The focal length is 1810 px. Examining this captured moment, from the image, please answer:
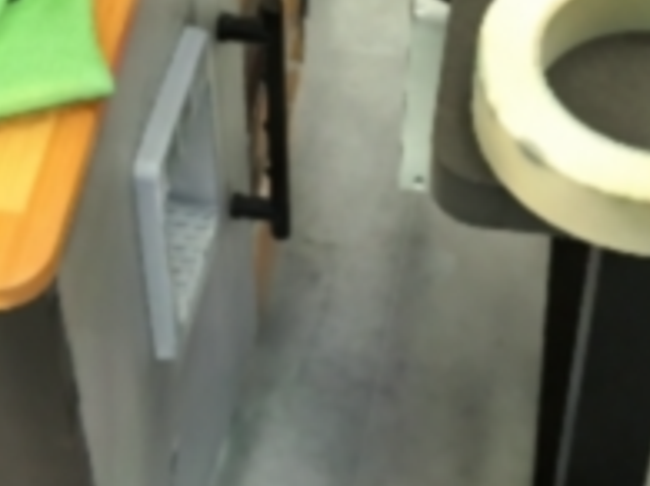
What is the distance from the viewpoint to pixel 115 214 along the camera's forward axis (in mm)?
883

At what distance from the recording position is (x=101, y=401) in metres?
0.917

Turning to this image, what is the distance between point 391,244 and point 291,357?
0.138 meters

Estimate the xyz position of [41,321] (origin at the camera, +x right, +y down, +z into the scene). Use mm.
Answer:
(-124, 34, 803)

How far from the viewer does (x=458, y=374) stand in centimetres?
139.0

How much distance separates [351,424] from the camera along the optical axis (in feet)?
4.467

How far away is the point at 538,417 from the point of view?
1.315m

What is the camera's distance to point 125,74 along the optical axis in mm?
860

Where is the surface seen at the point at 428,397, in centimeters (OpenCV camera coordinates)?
(7.9, 11.7, 137.6)

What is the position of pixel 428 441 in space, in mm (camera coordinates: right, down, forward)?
(77, 148, 1351)

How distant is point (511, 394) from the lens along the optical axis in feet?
4.518

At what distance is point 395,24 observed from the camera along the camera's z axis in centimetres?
164.0

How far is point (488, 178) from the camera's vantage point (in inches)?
21.36
